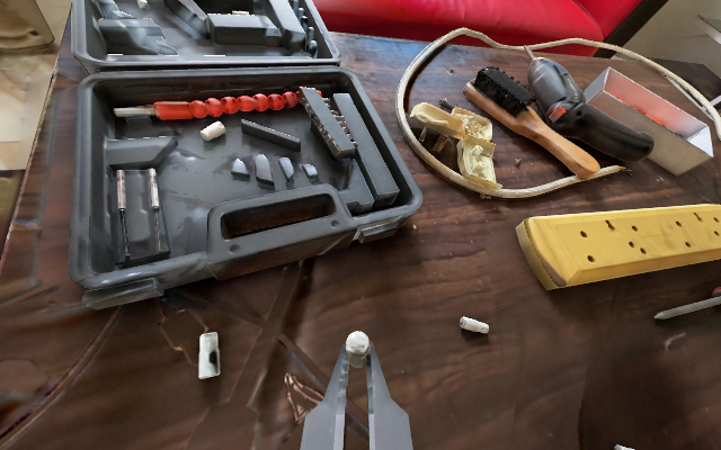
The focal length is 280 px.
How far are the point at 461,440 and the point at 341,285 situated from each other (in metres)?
0.119

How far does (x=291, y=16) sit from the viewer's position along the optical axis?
30.4 cm

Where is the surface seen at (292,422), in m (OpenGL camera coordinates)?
(-0.038, -0.109, -0.153)

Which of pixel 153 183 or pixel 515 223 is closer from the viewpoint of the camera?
pixel 153 183

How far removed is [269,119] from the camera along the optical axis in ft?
0.820

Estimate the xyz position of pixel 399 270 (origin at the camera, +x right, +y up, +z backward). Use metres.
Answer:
(0.030, -0.035, -0.212)

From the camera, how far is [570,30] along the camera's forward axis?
70.2 centimetres

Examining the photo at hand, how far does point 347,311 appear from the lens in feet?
0.620

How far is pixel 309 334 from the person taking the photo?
6.94 inches

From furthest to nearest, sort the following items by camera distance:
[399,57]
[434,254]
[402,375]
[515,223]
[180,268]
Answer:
[399,57] > [515,223] > [434,254] > [402,375] > [180,268]

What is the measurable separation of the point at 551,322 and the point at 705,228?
8.75 inches

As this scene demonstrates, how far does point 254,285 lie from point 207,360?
49 millimetres

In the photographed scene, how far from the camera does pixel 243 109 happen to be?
23.9 cm

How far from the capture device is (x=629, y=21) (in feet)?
2.483

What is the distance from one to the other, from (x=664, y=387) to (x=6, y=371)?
424mm

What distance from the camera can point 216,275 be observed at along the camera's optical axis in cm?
16.9

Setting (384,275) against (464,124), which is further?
(464,124)
